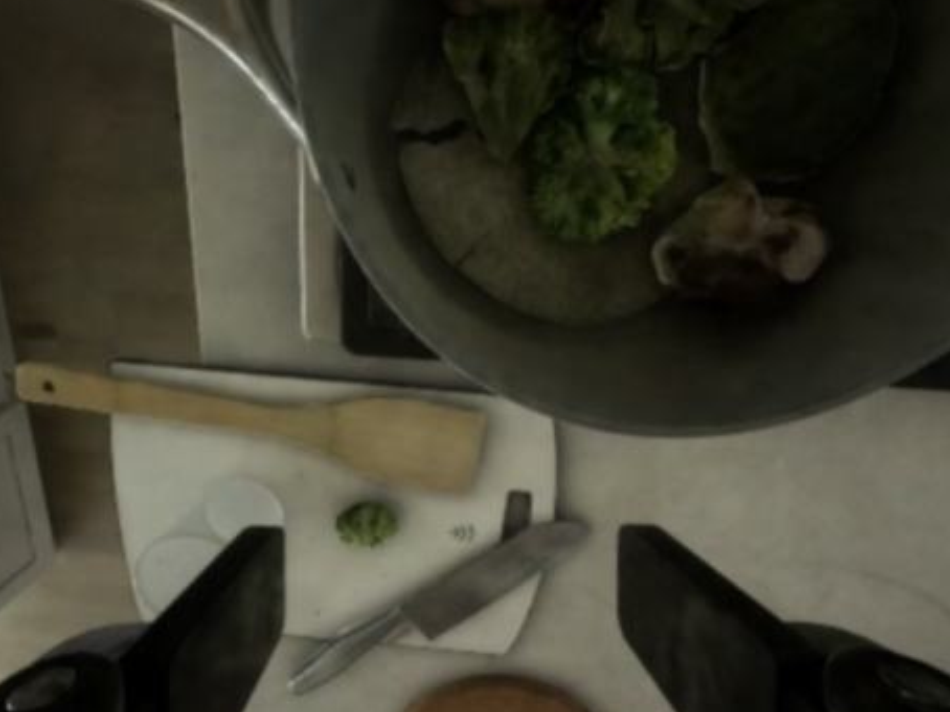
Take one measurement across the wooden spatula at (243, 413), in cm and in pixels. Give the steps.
Physical span ≈ 29.9 cm
Edges: (16, 376), (479, 453)
Span in the image = √((479 - 16)² + (453 - 376)²) = 469 px
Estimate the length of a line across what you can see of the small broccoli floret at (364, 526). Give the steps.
Physical span ≈ 3.6 cm
Edges: (343, 541), (390, 509)
Span in the image = √((390 - 343)² + (541 - 509)²) = 57 px
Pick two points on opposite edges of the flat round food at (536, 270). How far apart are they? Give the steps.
Physical span ≈ 4.6 cm
Edges: (489, 232), (564, 292)
Span in the image = √((564 - 489)² + (292 - 232)²) = 96 px
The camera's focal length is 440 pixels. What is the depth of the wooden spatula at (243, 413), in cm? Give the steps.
Distance from the camera = focal length · physical span / span in the image = 440 · 29.9 / 469 = 28.1 cm
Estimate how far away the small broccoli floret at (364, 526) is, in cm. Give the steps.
Distance from the camera = focal length · physical span / span in the image = 440 · 3.6 / 57 = 27.8 cm
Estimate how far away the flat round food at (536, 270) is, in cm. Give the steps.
Distance from the camera = focal length · physical span / span in the image = 440 · 4.6 / 96 = 21.1 cm
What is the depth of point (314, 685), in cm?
33.8
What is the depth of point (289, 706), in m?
0.370
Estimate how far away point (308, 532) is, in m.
0.312
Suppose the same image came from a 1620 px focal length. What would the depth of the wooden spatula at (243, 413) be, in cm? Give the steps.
Distance from the camera = focal length · physical span / span in the image = 1620 · 29.9 / 469 = 103.3 cm
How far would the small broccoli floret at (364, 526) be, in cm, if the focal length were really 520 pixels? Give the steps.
Distance from the camera = focal length · physical span / span in the image = 520 · 3.6 / 57 = 32.8 cm
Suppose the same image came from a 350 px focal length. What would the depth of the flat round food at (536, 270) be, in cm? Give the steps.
Distance from the camera = focal length · physical span / span in the image = 350 · 4.6 / 96 = 16.8 cm
